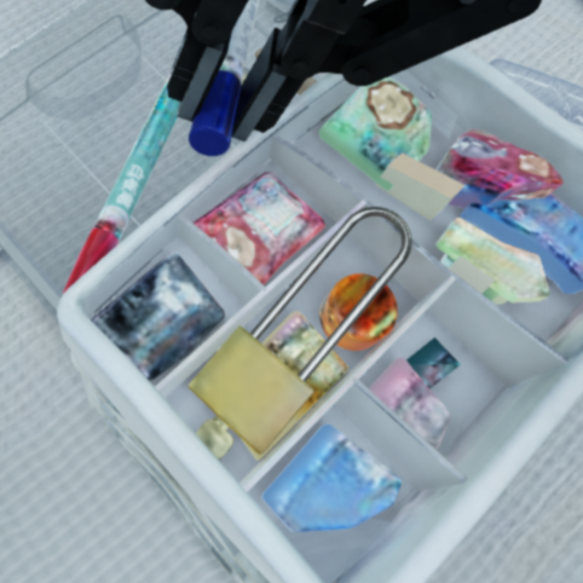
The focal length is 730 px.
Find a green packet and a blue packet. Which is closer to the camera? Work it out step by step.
Green packet: at (403, 125), depth: about 33.4 cm
Blue packet: at (336, 521), depth: about 25.2 cm
Compare the depths: 25.2 < 33.4
Answer: blue packet
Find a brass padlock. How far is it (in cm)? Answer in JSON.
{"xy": [264, 399], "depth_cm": 27.3}
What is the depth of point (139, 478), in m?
0.46
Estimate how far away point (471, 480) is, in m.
0.24
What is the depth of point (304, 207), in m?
0.32
